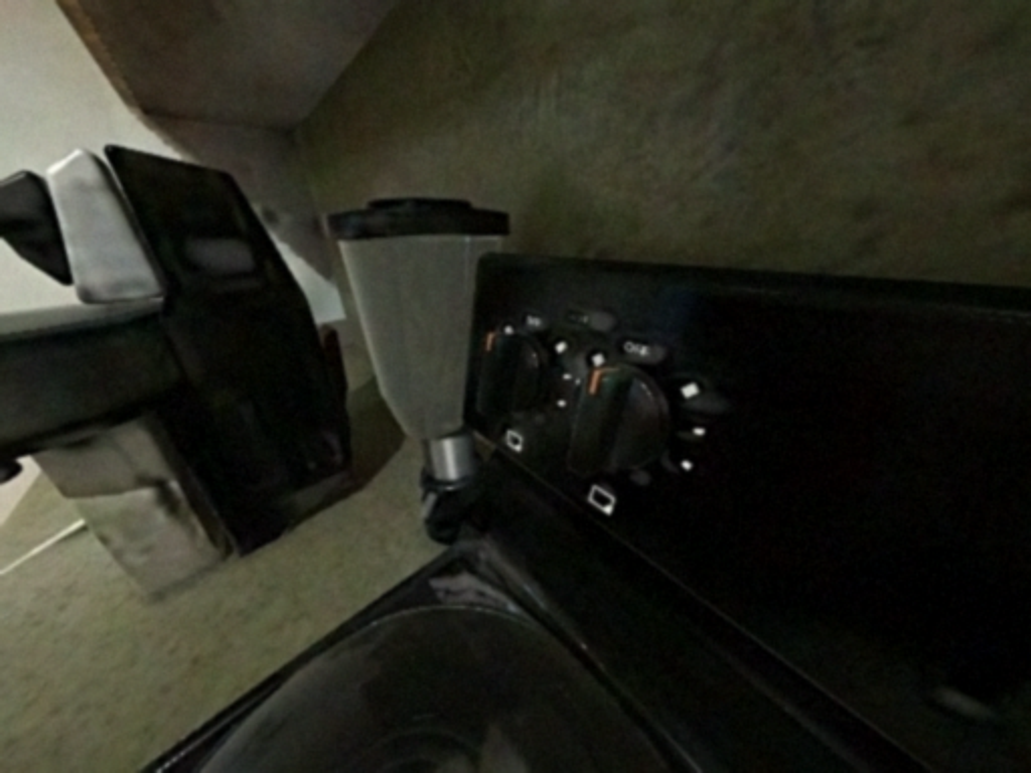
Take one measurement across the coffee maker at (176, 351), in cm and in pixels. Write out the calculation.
True size: about 42.8 cm
Opposite edges: (176, 159), (176, 585)
Apparent size = 585 - 159 = 426 px
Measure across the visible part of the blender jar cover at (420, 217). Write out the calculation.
True size: about 13.2 cm
Opposite edges: (324, 220), (509, 215)
Apparent size = sqrt((509 - 324)^2 + (220 - 215)^2) = 185 px
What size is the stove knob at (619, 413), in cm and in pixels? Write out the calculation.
True size: about 5.1 cm
Opposite edges: (616, 468), (623, 364)
Apparent size = sqrt((623 - 616)^2 + (468 - 364)^2) = 104 px
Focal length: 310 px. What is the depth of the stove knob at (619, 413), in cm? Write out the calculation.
Distance from the camera = focal length * true size / apparent size = 310 * 5.1 / 104 = 15.2 cm
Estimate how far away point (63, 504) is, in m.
0.461
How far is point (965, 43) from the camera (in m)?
0.123
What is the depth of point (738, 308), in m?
0.120
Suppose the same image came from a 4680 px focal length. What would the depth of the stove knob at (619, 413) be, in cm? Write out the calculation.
Distance from the camera = focal length * true size / apparent size = 4680 * 5.1 / 104 = 229.5 cm
